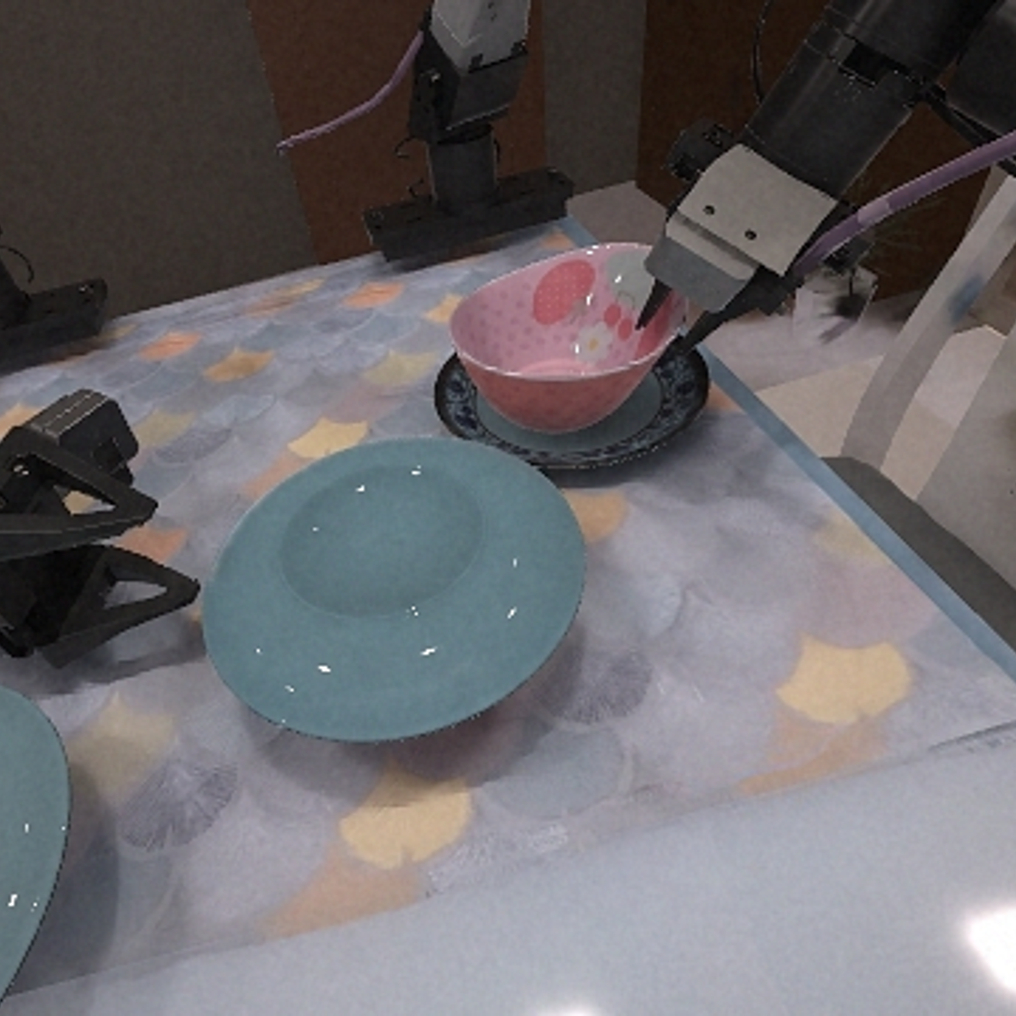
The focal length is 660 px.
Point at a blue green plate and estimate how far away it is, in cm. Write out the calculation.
Location: (362, 574)
Endpoints: (206, 651), (578, 527)
Span in pixels = √((578 − 206)² + (651 − 527)²) = 392 px
Real span ≈ 17.2 cm
Distance from the camera = focal length × real span / span in pixels = 660 × 17.2 / 392 = 29.0 cm
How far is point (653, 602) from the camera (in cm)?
33.3
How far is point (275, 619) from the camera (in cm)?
27.7
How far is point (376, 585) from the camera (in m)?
0.280
